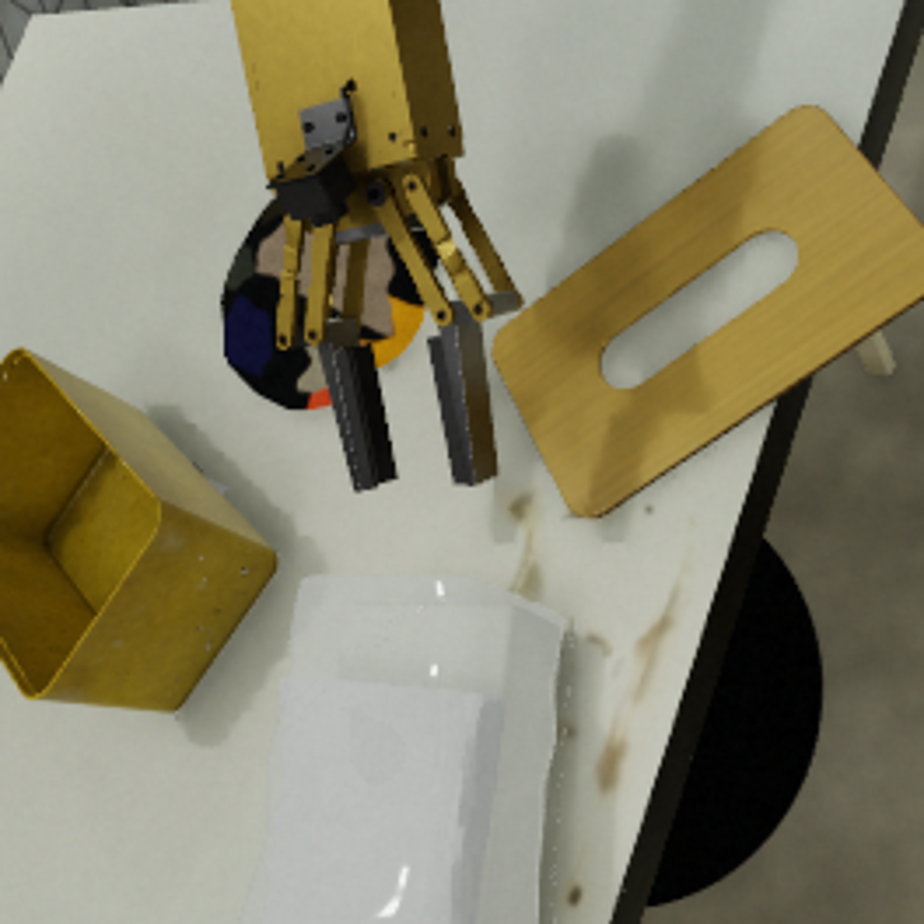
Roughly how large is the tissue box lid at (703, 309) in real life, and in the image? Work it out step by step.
True span ≈ 20.7 cm
Edges: (528, 430), (888, 183)
Span in pixels = √((888 − 528)² + (430 − 183)²) = 437 px
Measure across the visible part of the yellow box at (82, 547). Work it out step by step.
True span ≈ 16.9 cm
Edges: (2, 661), (162, 434)
Span in pixels = √((162 − 2)² + (661 − 434)²) = 278 px
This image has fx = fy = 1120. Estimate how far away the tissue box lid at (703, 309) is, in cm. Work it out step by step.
Distance = focal length × true span / span in pixels = 1120 × 20.7 / 437 = 53.1 cm
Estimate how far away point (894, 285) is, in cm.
49.9
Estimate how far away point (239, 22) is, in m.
0.49
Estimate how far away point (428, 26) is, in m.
0.47
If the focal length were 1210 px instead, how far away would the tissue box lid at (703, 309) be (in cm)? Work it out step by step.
Distance = focal length × true span / span in pixels = 1210 × 20.7 / 437 = 57.3 cm
